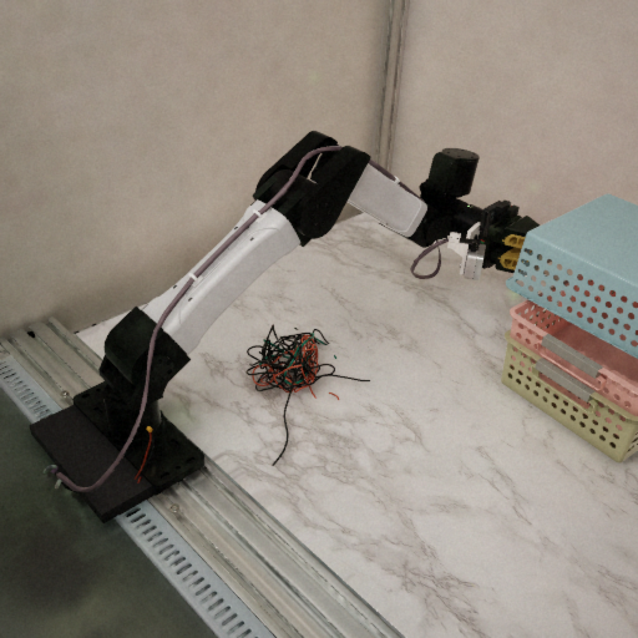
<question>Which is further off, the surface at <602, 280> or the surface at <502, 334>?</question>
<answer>surface at <502, 334></answer>
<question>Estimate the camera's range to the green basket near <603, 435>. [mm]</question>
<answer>876</answer>
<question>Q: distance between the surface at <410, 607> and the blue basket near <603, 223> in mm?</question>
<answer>553</answer>
